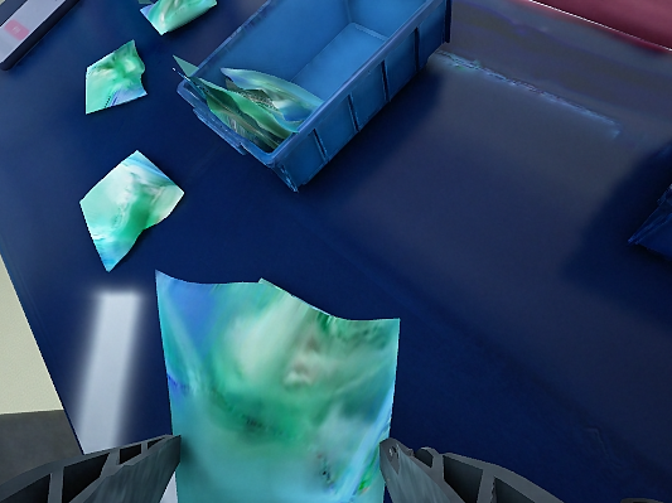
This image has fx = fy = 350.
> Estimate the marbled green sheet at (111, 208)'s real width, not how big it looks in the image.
Maybe 7.0 cm.
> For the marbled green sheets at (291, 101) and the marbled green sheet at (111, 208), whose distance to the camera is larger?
The marbled green sheet is more distant.
